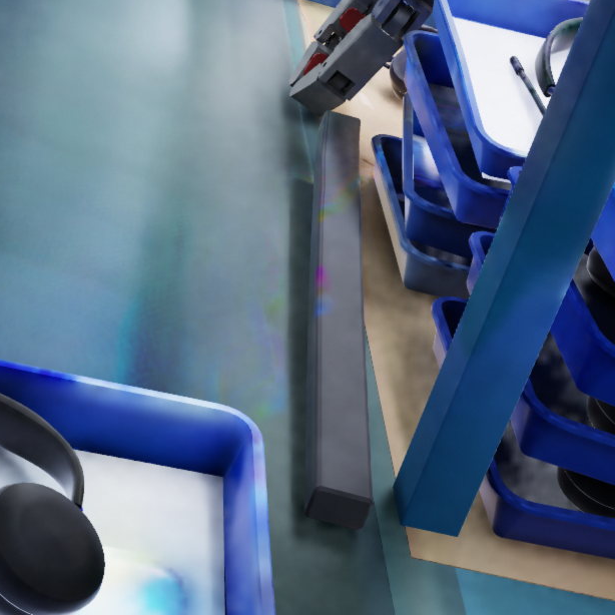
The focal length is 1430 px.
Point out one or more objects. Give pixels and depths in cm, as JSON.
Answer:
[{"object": "black headset", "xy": [53, 586], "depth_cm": 64.1}]

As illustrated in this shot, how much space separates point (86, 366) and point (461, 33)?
46.2 cm

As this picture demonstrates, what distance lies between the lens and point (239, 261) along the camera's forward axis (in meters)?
1.051

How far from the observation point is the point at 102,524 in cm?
74.6

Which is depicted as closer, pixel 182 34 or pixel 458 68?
pixel 458 68

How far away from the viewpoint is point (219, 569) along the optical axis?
29.39 inches

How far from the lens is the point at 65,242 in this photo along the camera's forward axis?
0.992 metres

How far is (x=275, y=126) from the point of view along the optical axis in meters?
1.289

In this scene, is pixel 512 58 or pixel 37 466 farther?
pixel 512 58

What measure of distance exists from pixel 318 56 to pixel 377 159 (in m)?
0.179

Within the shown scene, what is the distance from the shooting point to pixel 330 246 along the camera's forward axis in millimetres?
1035

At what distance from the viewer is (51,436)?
29.33 inches

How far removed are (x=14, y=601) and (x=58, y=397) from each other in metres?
0.169

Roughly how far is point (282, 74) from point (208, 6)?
0.153m

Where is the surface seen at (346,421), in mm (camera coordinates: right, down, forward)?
(23, 68, 863)

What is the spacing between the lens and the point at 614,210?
33.04 inches

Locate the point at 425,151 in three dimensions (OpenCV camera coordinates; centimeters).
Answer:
(10.2, -13.5, 124.3)

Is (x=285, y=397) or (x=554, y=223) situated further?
(x=285, y=397)
